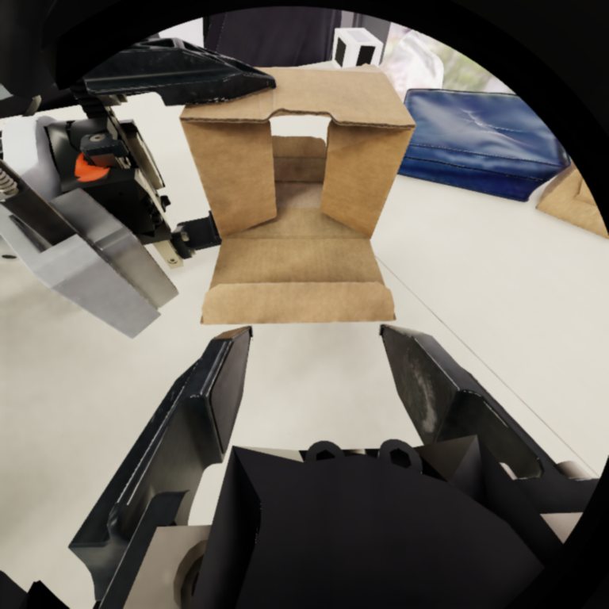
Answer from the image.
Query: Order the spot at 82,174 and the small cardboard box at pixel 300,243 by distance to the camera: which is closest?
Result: the spot at 82,174
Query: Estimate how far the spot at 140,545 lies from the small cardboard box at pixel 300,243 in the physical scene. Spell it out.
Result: one hundred forty-five millimetres
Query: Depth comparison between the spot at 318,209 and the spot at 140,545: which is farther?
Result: the spot at 318,209
